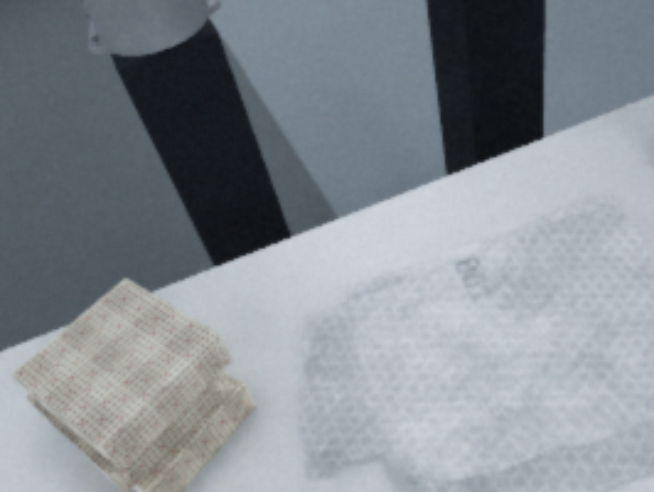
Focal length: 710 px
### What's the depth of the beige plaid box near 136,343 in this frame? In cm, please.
Roughly 47.2 centimetres

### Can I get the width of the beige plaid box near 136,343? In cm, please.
Roughly 10.3 centimetres

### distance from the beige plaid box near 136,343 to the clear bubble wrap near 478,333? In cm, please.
Roughly 24.5 centimetres

